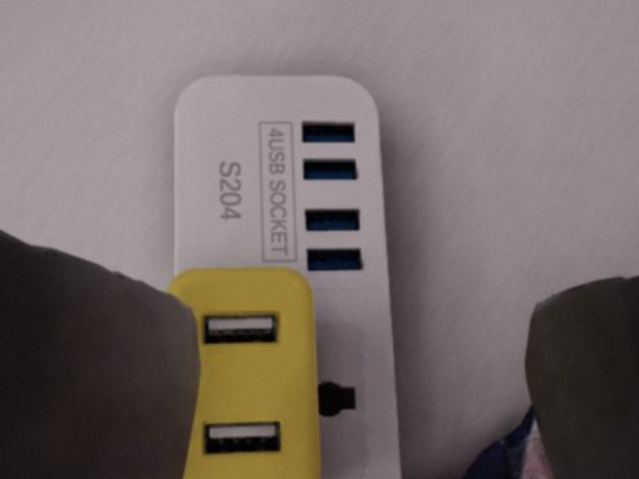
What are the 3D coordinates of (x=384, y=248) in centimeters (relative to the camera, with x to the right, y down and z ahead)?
(1.5, 0.2, 19.9)

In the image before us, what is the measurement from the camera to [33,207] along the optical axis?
0.734 feet

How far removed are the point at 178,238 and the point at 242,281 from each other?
0.170ft

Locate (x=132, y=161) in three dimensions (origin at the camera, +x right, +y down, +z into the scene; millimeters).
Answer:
(-51, -21, 230)

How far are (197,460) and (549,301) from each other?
7.0cm

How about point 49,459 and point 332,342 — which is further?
point 332,342

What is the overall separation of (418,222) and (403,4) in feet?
0.22

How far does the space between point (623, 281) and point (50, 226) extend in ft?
0.59

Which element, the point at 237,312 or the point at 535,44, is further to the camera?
the point at 535,44

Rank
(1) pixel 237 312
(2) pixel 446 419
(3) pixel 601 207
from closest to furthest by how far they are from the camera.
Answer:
(1) pixel 237 312 < (2) pixel 446 419 < (3) pixel 601 207

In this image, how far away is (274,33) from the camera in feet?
0.80

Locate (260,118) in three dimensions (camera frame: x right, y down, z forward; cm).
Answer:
(-1.4, -2.9, 20.4)

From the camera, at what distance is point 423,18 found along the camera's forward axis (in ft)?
0.83

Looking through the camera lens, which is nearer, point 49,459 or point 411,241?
point 49,459

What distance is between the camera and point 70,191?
0.742 ft

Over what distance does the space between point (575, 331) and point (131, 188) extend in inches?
6.47

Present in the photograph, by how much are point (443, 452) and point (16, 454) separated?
18.7 cm

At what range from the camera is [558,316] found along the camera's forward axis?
0.09 meters

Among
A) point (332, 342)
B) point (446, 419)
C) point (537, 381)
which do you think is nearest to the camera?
point (537, 381)

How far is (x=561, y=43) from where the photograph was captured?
0.26 m

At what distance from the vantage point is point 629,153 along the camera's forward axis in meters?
0.25

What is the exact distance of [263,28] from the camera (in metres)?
0.24

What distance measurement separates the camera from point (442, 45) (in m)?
0.25
